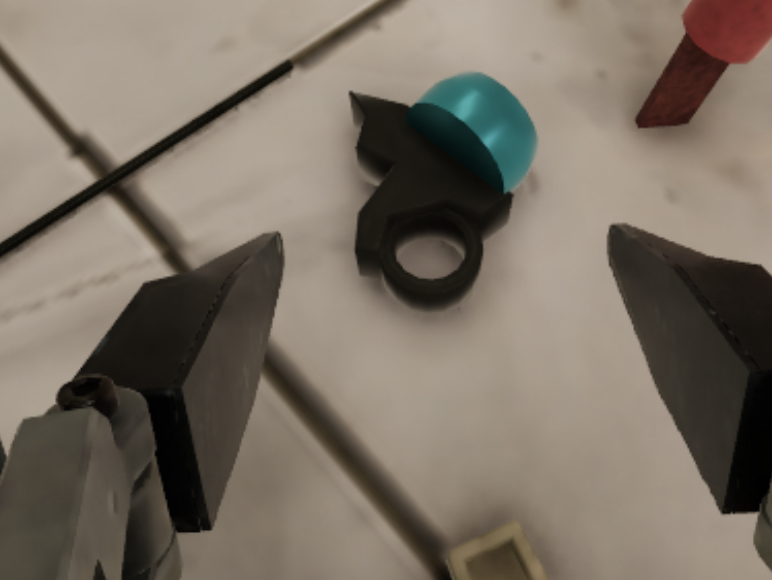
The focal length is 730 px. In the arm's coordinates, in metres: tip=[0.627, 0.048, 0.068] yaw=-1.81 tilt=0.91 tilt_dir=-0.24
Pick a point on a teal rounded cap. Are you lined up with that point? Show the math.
Teal rounded cap: at (455, 157)
Going straight down, the gripper lands at: (442, 327)
Gap right in the picture: about 0.004 m
Gap up in the picture: about 0.038 m
Picture right, in the arm's axes = (cos(yaw), sin(yaw)) = (cos(-1.81), sin(-1.81)) = (-0.237, -0.972)
Picture up, in the arm's axes = (-sin(yaw), cos(yaw)) = (0.972, -0.237)
Move = gap right * picture right + gap up * picture up = 0.004 * (-0.237, -0.972) + 0.038 * (0.972, -0.237) = (0.036, -0.013) m
New position = tip + move = (0.627, 0.048) + (0.036, -0.013) = (0.663, 0.035) m
Length of the move = sqrt(0.036^2 + (-0.013)^2) = 0.038 m
Lined up (within 0.02 m)? 0.038 >= 0.02, so no
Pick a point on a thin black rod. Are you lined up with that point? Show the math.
Thin black rod: at (193, 124)
Going straight down, the gripper lands at: (442, 327)
Gap right in the picture: about -0.066 m
Gap up in the picture: about 0.060 m
Picture right, in the arm's axes = (cos(yaw), sin(yaw)) = (cos(-1.81), sin(-1.81)) = (-0.237, -0.972)
Picture up, in the arm's axes = (-sin(yaw), cos(yaw)) = (0.972, -0.237)
Move = gap right * picture right + gap up * picture up = -0.066 * (-0.237, -0.972) + 0.060 * (0.972, -0.237) = (0.074, 0.050) m
New position = tip + move = (0.627, 0.048) + (0.074, 0.050) = (0.701, 0.098) m
Length of the move = sqrt(0.074^2 + 0.050^2) = 0.089 m
Lined up (within 0.02 m)? 0.089 >= 0.02, so no
